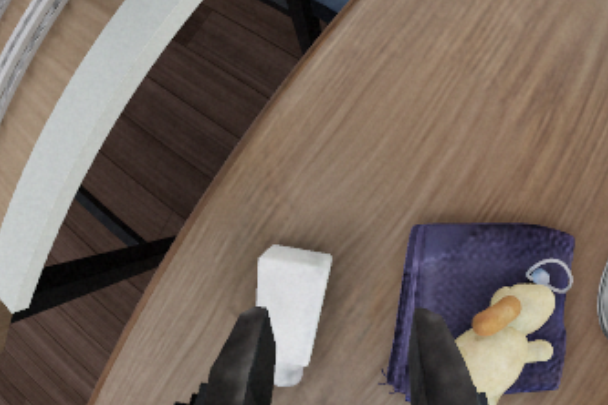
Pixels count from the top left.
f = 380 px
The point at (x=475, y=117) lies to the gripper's right.
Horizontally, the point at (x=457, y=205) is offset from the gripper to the right.
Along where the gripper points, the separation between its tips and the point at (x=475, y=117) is 11.3 centimeters.
